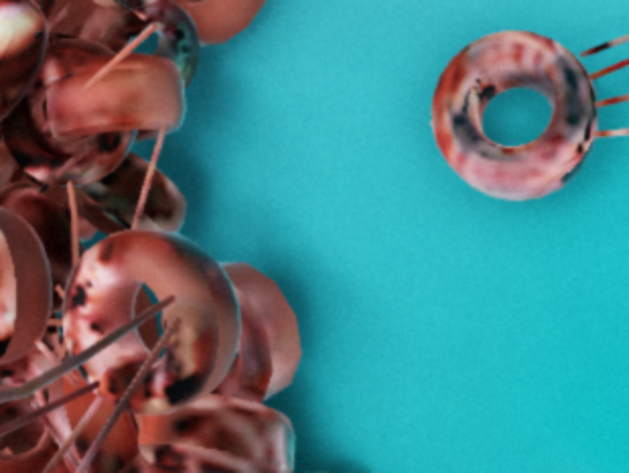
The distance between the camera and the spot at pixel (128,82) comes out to eight centimetres.
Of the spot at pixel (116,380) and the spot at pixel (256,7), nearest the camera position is the spot at pixel (116,380).
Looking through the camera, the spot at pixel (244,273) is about nine centimetres away.
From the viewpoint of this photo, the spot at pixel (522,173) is seven centimetres away.
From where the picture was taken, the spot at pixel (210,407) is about eight centimetres away.
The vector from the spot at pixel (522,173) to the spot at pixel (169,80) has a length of six centimetres.
